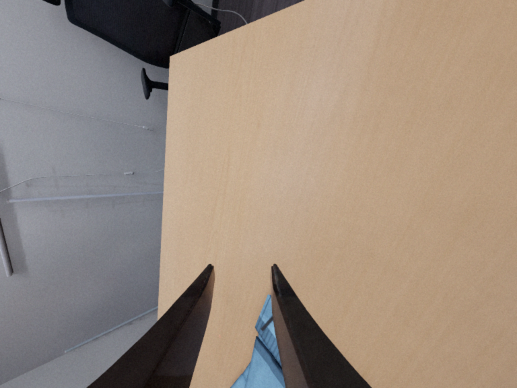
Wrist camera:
The axial distance from the jaws to point (473, 320) is 10 millimetres.
Lining my fingers up with point (473, 320) takes a sideways move of 180 millimetres right.
Compared with the fingertips, point (206, 254) sits off to the side by 122 millimetres left.
The straight-line distance between the gripper tips and point (234, 234) is 264 millimetres.
